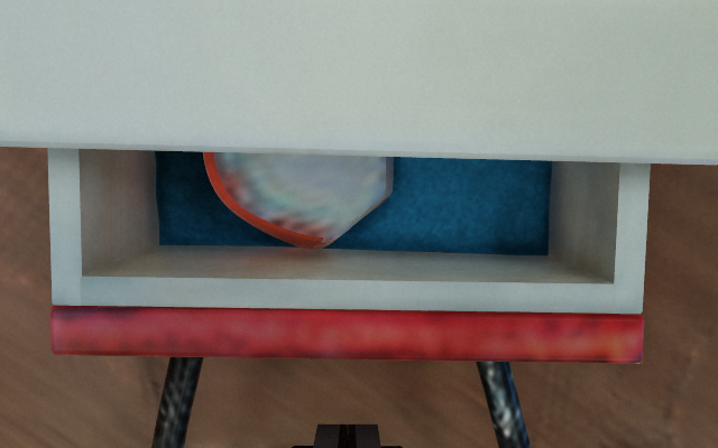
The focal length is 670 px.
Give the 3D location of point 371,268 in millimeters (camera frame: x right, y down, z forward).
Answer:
(3, 9, 140)

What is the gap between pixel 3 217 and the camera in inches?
8.27

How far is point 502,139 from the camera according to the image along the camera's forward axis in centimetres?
10.7

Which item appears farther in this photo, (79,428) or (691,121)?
(79,428)

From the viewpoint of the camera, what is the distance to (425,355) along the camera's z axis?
127mm

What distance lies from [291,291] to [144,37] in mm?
51

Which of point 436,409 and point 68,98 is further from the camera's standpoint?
point 436,409

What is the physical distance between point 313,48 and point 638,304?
0.250 feet

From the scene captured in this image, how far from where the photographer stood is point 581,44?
10.6cm

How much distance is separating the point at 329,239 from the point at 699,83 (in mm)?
83

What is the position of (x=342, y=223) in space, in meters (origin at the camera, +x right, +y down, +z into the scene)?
(-0.004, 0.000, 0.156)

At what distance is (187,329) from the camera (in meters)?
0.126

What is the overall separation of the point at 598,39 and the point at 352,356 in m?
0.070

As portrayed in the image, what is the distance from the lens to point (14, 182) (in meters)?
0.209

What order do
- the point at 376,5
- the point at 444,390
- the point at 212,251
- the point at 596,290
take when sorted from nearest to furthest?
the point at 376,5 → the point at 596,290 → the point at 212,251 → the point at 444,390

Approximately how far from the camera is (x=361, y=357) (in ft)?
0.418

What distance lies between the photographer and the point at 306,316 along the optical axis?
0.414 feet

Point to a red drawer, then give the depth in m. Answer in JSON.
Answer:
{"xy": [591, 258], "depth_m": 0.138}
